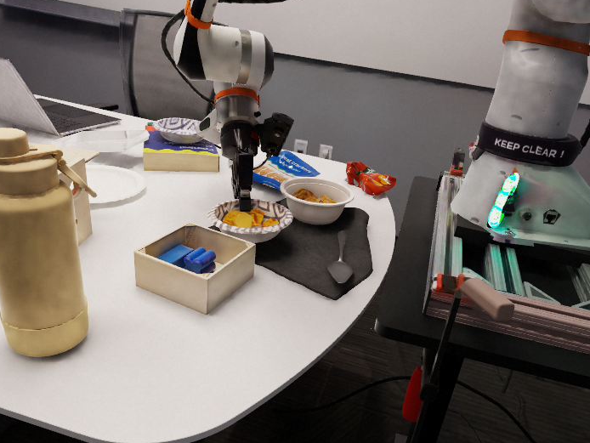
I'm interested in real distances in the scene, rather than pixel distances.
(1) how far between the point at (430, 218) and the point at (456, 354)
Round it.
Solution: Roughly 36 cm in a straight line.
(2) Is it the open wooden box at (235, 269) or the patterned bowl at (267, 207) that's farther from the camera?
Solution: That would be the patterned bowl.
(3) Length of the straight line joining the patterned bowl at (267, 207) and the open wooden box at (235, 269)? Round it.
Solution: 22 cm
(4) For my depth test, please say which of the tan water bottle at (19, 261) and the point at (430, 218) is the farther object.
Solution: The farther one is the point at (430, 218).
(5) What's the distance to the point at (479, 116) from the camera position? Round it.
Solution: About 225 cm.
(6) Give me the depth of the point at (396, 331). Round it.
Solution: I'd estimate 53 cm.
